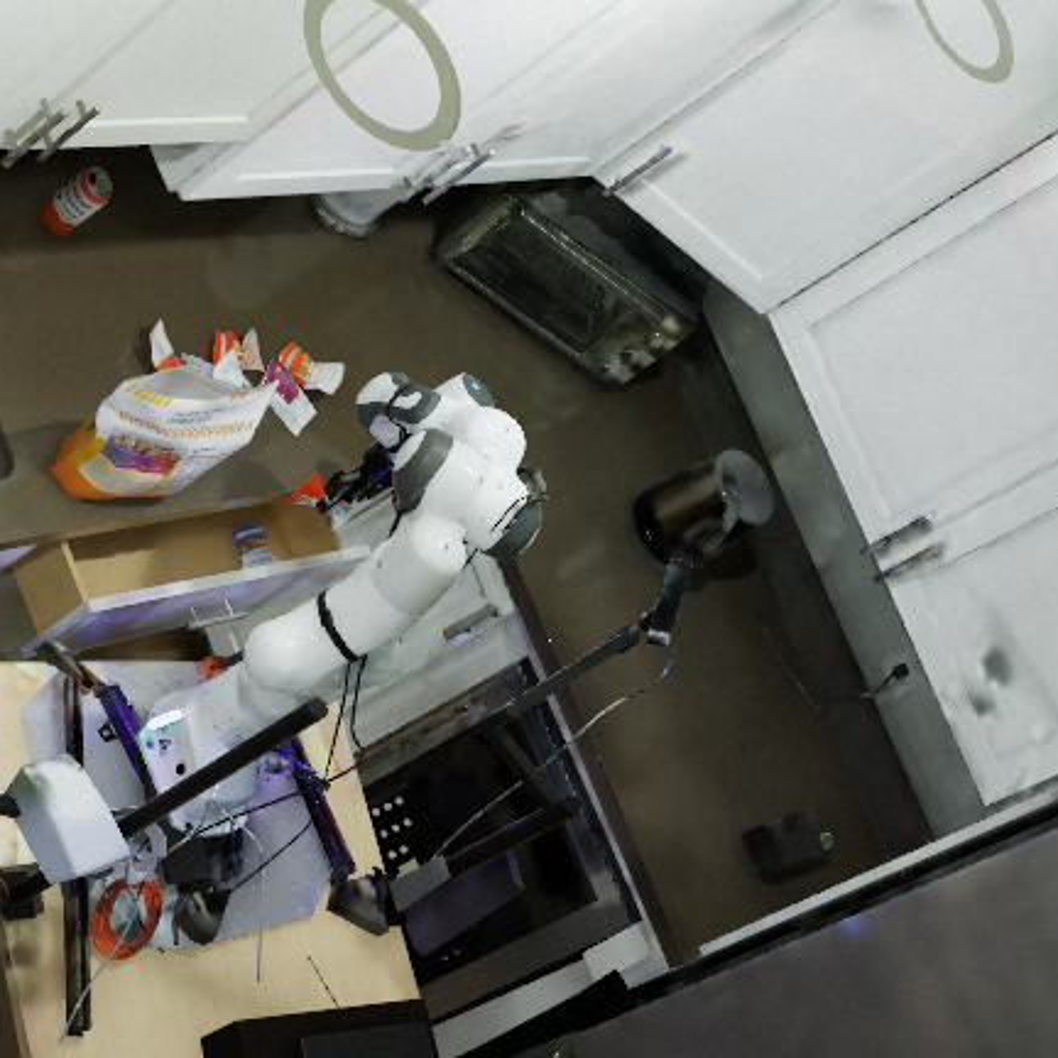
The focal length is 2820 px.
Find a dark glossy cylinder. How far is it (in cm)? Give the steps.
Location: (723, 510)
Endpoints: (651, 536), (766, 479)
Size in the image = sqrt((766 - 651)^2 + (536 - 479)^2) = 128 px
Actual size: about 22.7 cm
Depth = focal length * actual size / size in the image = 2820 * 22.7 / 128 = 500.1 cm
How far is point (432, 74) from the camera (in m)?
3.878
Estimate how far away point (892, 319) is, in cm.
466.8
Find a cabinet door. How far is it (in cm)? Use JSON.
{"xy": [939, 363], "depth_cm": 462.4}
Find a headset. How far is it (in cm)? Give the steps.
Location: (82, 843)
Endpoints: (46, 876), (105, 800)
Size in the image = sqrt((105 - 46)^2 + (876 - 800)^2) = 96 px
Actual size: about 12.1 cm
Depth = focal length * actual size / size in the image = 2820 * 12.1 / 96 = 355.4 cm
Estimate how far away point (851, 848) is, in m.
5.114
